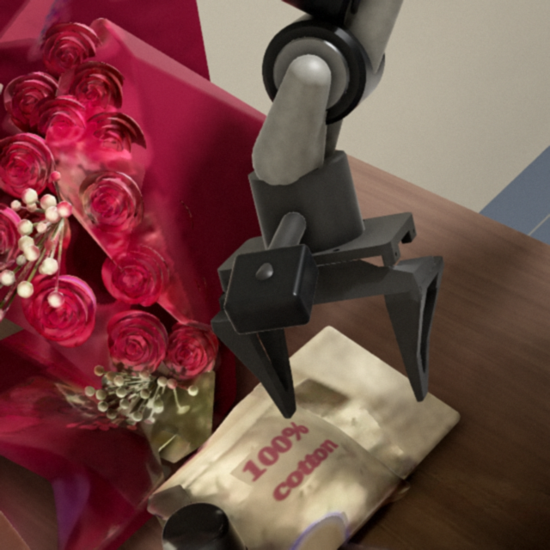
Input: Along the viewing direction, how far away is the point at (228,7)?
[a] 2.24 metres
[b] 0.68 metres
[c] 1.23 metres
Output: [a]
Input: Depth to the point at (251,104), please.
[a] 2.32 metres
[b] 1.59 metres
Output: [a]
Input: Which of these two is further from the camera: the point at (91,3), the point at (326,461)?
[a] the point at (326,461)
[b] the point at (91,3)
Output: [b]
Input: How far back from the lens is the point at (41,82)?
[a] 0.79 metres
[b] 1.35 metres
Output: [b]
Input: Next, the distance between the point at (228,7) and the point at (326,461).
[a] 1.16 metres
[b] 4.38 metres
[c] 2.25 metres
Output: [a]
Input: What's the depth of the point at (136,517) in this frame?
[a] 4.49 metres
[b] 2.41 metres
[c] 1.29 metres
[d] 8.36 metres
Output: [c]
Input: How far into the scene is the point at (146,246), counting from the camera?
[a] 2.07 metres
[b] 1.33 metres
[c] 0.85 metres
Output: [b]
